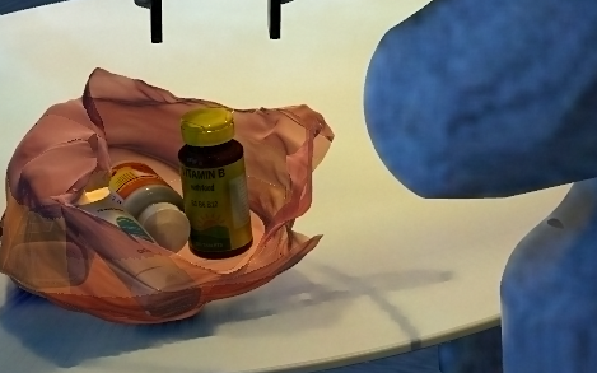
[INFO] depth of the spot at pixel (582, 84): 4.4 feet.
[INFO] est. distance the spot at pixel (3, 150) to the bottle at (222, 234): 1.1 feet.
[INFO] camera depth of the bottle at (222, 234): 6.5 feet.
[INFO] viewer distance to the spot at pixel (3, 283): 6.6 feet.
